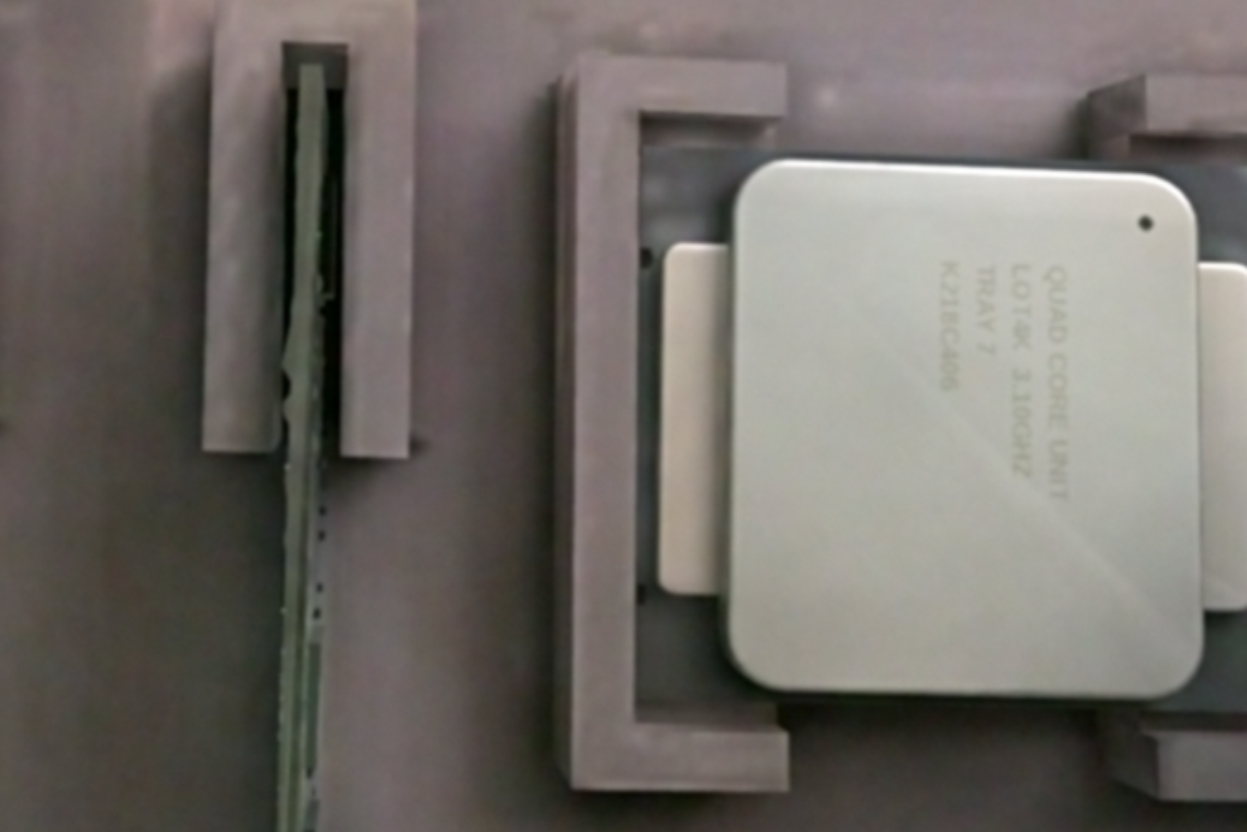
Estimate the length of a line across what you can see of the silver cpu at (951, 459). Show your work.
Physical size: about 4.3 cm
Opposite edges: (947, 706), (958, 157)
Size in pixels = sqrt((958 - 947)^2 + (706 - 157)^2) = 549 px
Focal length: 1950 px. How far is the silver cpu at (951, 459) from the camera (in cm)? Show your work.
Depth = focal length * physical size / size in pixels = 1950 * 4.3 / 549 = 15.3 cm
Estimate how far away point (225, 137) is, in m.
0.15
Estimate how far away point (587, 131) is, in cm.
15.9
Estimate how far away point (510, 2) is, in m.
0.17
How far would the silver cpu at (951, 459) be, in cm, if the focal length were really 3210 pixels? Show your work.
Depth = focal length * physical size / size in pixels = 3210 * 4.3 / 549 = 25.1 cm
